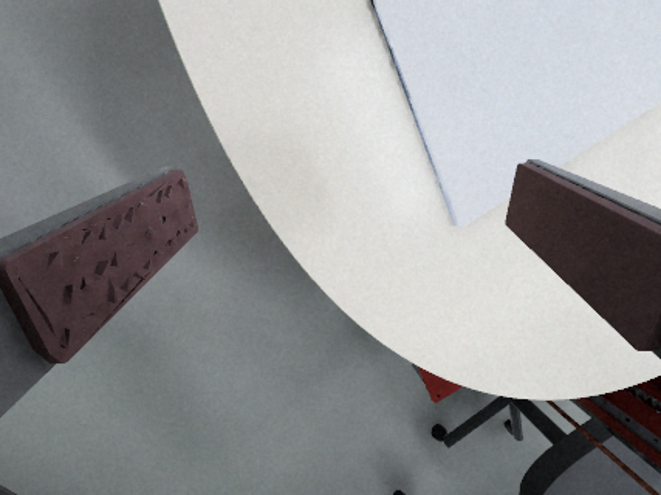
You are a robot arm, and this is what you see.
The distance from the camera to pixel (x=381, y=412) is 117.4 cm.
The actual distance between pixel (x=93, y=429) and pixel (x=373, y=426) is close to 85.4 cm.
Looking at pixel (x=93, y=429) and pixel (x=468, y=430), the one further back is pixel (x=468, y=430).
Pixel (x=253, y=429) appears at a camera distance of 106.7 cm.
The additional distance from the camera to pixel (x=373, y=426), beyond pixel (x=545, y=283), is 93.9 cm.
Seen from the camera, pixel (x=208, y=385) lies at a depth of 98.4 cm.
